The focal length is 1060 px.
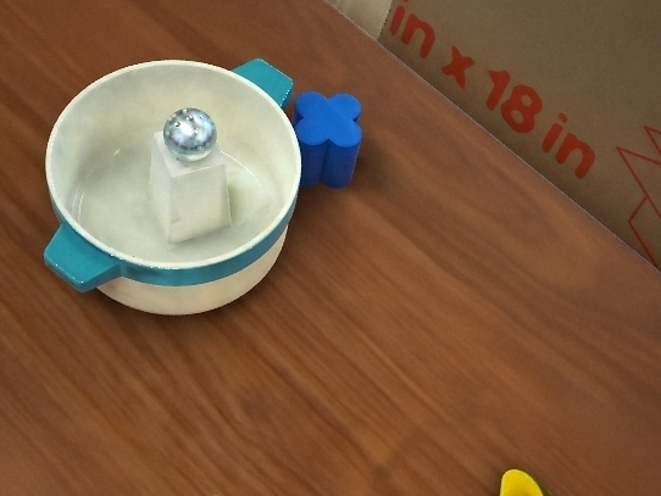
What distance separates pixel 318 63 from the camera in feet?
2.094

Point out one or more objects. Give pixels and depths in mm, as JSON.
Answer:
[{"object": "salt cellar", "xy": [178, 188], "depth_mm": 520}, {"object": "blue flower shaped block", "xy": [334, 159], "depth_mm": 570}, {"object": "white pot", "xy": [100, 199], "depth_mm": 567}]

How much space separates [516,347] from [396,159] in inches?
5.15

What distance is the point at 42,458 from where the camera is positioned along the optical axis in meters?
0.493

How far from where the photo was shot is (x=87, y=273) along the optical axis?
1.586 ft

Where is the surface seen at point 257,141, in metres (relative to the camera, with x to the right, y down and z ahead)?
(-0.039, -0.057, 0.573)

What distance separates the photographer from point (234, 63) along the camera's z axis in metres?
0.631

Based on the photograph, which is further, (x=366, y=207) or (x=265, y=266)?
(x=366, y=207)

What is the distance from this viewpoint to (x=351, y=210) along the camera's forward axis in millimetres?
586

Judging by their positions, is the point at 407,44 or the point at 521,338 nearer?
the point at 521,338

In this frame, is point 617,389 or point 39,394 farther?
point 617,389

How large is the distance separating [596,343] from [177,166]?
23.7 centimetres

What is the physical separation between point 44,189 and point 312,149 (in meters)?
0.148

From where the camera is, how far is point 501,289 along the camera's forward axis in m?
0.571

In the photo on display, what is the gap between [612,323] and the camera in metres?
0.567

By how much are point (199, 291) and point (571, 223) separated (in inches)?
8.65

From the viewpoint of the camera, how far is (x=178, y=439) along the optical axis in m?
0.506

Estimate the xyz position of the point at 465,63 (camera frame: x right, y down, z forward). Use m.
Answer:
(0.082, -0.112, 0.651)
